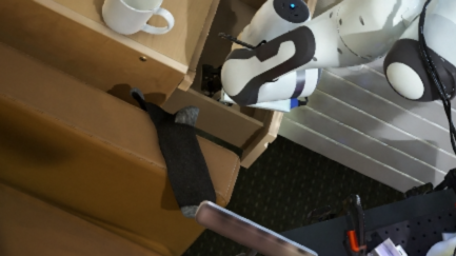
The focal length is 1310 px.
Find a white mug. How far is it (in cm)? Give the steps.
Pixel: (133, 17)
Opposite edges: (103, 17), (173, 17)
Apparent size = 173 - 103 = 70 px
True size ~ 13.1 cm
Depth = focal length * true size / apparent size = 1310 * 13.1 / 70 = 245.2 cm
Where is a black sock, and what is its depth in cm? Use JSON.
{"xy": [183, 150], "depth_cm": 231.1}
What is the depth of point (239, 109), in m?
2.612
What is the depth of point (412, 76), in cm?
193.8
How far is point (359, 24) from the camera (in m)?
2.035
